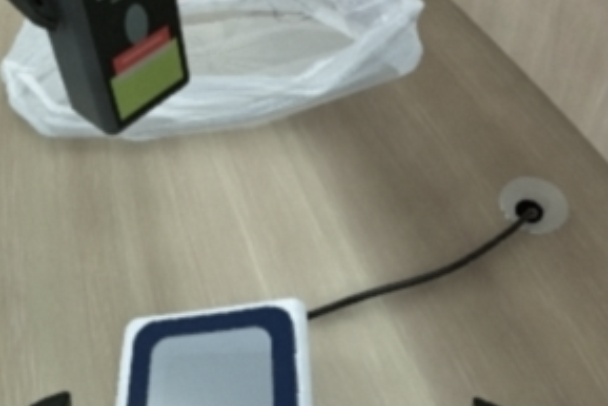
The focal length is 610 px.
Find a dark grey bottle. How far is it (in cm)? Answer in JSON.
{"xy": [125, 72], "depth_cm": 28.8}
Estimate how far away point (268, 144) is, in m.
0.47
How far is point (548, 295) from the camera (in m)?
0.36
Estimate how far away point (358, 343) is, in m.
0.34
